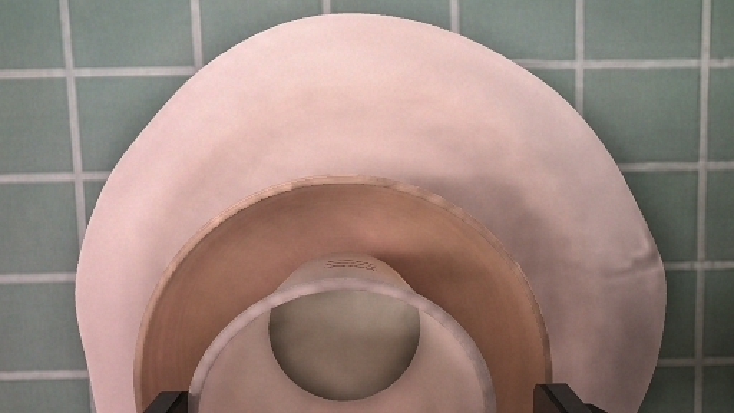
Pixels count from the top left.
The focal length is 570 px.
How far does point (224, 393) lie from the point of view of this shot? -> approximately 155 mm
Point (685, 194) farther than point (443, 334) by? -> approximately 51 mm
Which is the more distant of point (522, 286) and point (588, 316)? -> point (588, 316)
